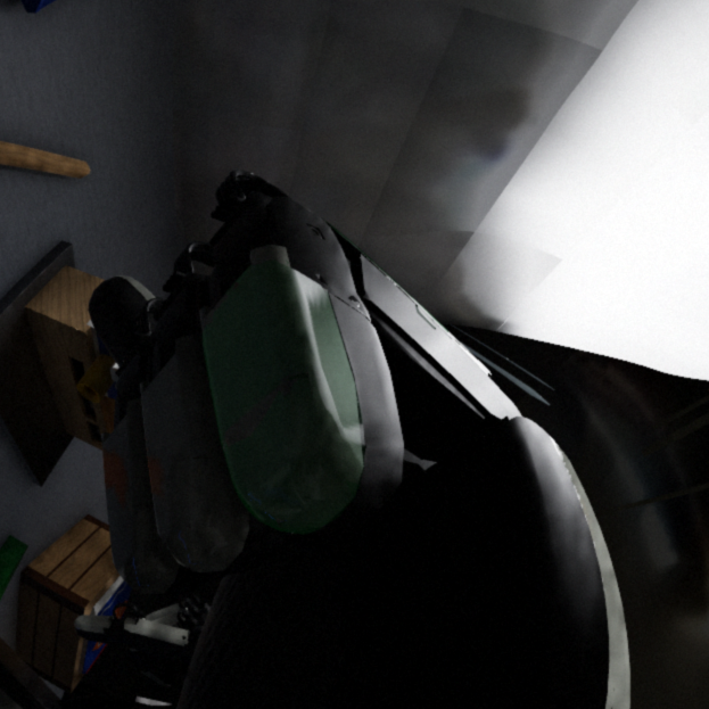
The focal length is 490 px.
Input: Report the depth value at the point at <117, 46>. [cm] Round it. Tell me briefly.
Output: Looking through the camera, the point at <117, 46> is about 25 cm away.
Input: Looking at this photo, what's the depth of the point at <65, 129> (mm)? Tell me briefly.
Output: The point at <65, 129> is at a depth of 248 mm.
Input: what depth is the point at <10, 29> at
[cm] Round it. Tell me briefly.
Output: The range from the camera to the point at <10, 29> is 16 cm.
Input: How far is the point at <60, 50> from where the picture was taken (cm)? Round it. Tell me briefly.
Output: The range from the camera to the point at <60, 50> is 21 cm.
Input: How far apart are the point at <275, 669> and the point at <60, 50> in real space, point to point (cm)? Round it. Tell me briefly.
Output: The Euclidean distance from the point at <275, 669> to the point at <60, 50> measures 31 cm.
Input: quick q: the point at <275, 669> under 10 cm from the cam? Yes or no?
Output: Yes.
